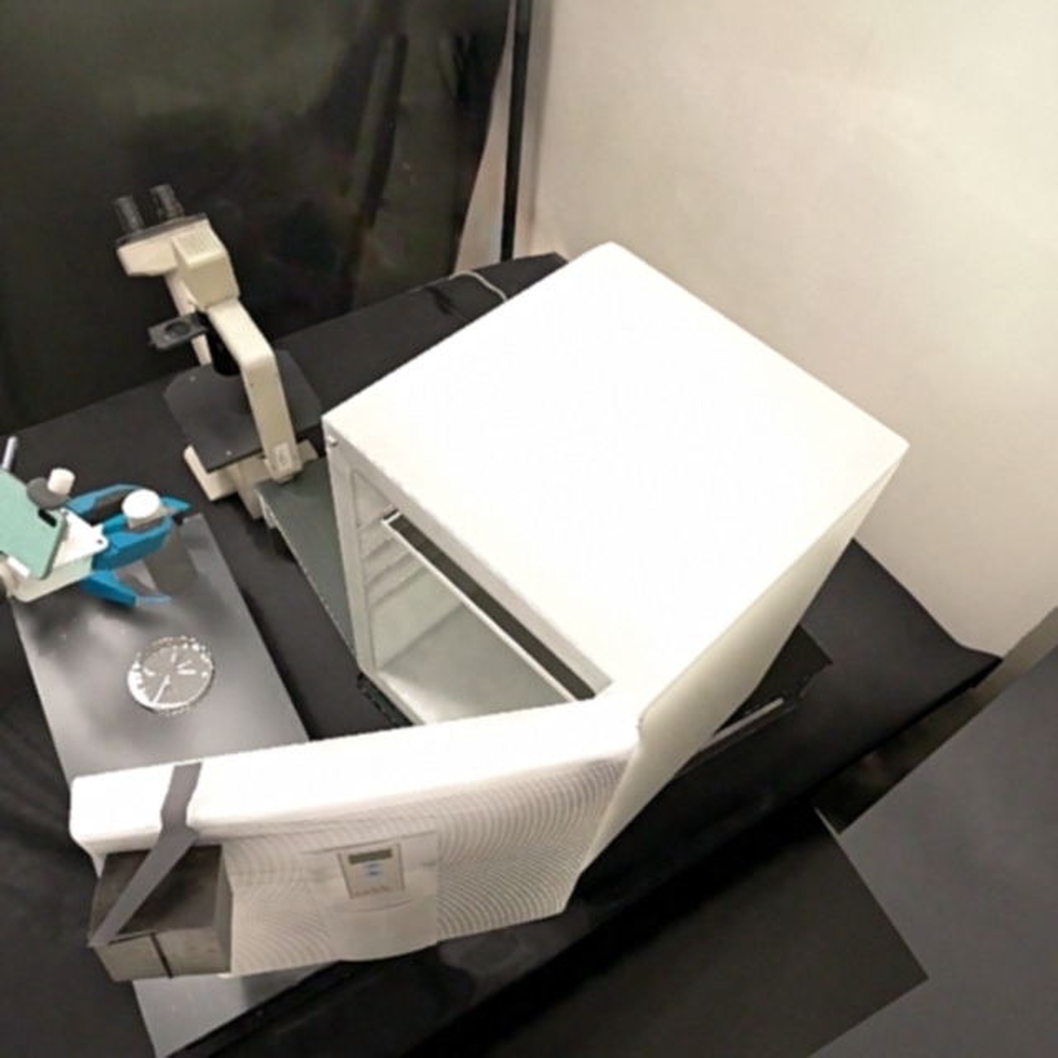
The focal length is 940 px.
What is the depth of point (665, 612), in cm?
65.3
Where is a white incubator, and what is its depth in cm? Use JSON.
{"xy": [546, 635], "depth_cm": 65.7}
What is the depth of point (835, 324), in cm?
135.4
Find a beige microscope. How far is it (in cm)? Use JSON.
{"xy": [227, 424], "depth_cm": 129.7}
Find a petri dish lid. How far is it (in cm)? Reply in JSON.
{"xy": [154, 680], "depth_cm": 108.4}
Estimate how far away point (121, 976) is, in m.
0.55
